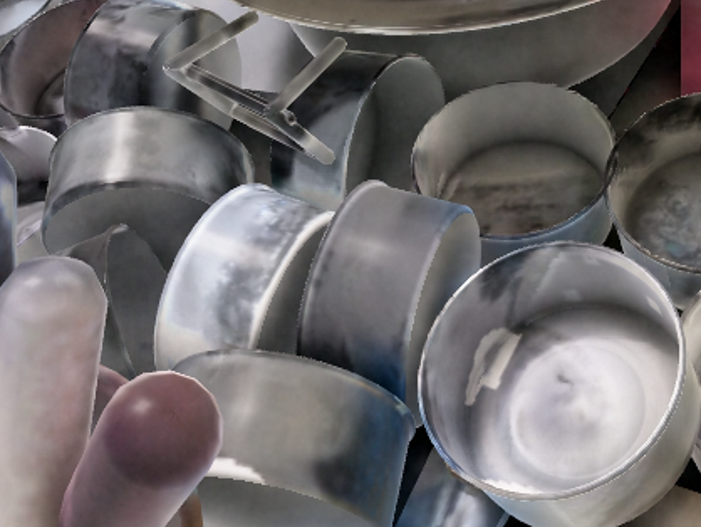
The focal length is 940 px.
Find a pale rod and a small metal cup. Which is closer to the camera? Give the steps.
Pale rod: at (36, 331), depth ≈ 10.1 cm
Small metal cup: at (574, 324), depth ≈ 16.4 cm
Depths: 10.1 < 16.4
Closer: pale rod
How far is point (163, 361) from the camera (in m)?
0.160
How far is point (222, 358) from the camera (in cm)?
14.4
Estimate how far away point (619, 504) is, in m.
0.135
